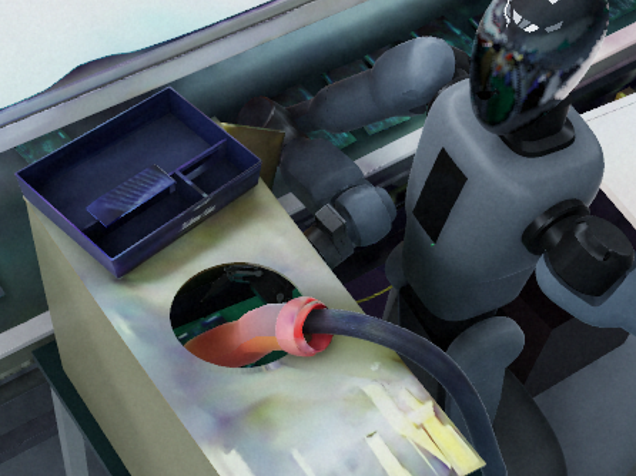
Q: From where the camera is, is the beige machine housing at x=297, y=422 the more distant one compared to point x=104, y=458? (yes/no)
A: no
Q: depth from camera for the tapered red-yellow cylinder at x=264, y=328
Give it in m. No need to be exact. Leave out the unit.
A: 1.4
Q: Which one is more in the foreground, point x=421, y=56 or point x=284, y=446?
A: point x=284, y=446
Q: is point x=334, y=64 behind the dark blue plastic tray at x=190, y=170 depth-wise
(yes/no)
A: yes
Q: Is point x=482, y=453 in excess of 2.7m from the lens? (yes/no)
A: no
